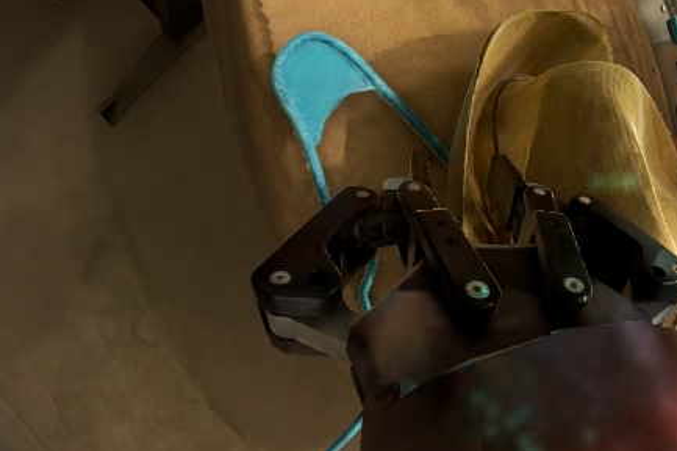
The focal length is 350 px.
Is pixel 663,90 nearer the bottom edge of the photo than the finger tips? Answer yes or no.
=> No.
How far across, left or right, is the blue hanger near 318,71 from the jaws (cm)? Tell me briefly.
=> About 7.0 centimeters left.
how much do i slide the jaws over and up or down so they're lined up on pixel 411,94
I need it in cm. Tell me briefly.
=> About 2.0 centimeters left and 2.2 centimeters up.
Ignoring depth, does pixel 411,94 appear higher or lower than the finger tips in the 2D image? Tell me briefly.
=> Pixel 411,94 is higher in the 2D image.
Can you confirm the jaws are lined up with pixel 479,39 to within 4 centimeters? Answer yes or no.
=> No
